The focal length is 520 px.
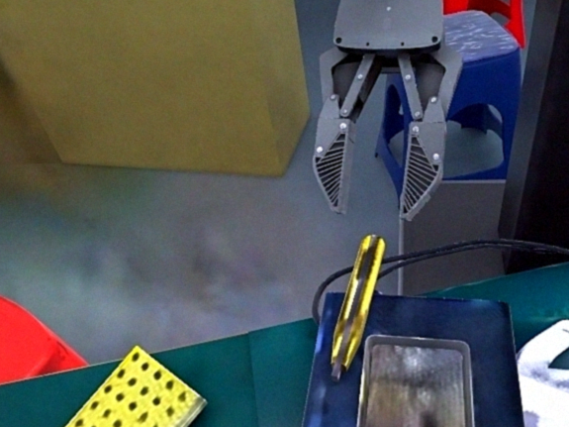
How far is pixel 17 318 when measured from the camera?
94.4 cm

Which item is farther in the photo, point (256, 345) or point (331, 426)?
point (256, 345)

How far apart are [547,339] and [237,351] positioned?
26.2 cm

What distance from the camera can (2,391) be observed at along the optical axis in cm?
48.0

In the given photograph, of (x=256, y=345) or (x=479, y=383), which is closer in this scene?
(x=479, y=383)

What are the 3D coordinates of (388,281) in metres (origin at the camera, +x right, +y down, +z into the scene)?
(0.288, 0.189, 1.440)

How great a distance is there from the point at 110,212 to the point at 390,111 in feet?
3.42

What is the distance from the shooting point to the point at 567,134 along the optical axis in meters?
0.80

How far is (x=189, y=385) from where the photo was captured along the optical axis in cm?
45.4

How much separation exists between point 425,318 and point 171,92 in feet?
4.96

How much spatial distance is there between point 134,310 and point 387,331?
1.26m

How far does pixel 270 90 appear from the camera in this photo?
166.5 cm

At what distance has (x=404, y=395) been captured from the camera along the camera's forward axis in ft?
1.07

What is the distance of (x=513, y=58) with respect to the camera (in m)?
1.34

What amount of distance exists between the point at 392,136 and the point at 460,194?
0.65m

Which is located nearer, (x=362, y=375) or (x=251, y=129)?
(x=362, y=375)

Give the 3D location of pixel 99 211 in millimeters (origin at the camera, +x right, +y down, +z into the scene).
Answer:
(-666, -7, 1873)

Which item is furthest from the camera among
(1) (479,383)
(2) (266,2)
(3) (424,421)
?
(2) (266,2)

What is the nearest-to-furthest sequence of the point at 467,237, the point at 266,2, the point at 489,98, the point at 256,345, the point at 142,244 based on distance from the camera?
the point at 256,345 → the point at 467,237 → the point at 489,98 → the point at 266,2 → the point at 142,244

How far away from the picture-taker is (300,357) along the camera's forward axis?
0.45m

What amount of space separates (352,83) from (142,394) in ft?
1.01

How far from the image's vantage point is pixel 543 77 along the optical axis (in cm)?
77.0

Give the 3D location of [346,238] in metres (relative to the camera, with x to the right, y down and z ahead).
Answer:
(0.190, 0.076, 1.585)
